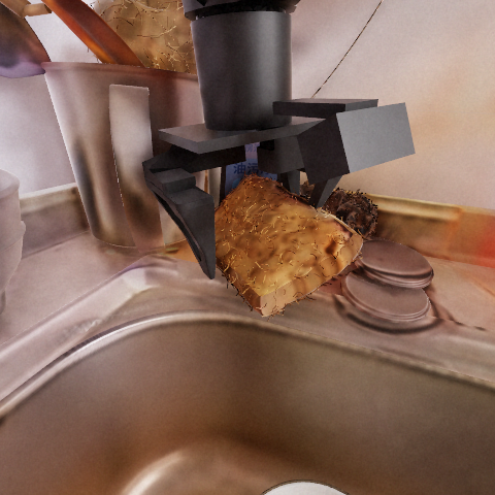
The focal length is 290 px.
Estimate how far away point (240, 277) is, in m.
0.20
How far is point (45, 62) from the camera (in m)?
0.21
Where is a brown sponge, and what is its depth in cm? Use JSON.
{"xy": [286, 236], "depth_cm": 21.3}
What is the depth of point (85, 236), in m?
0.31
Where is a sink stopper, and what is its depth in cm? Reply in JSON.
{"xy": [382, 308], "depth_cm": 20.5}
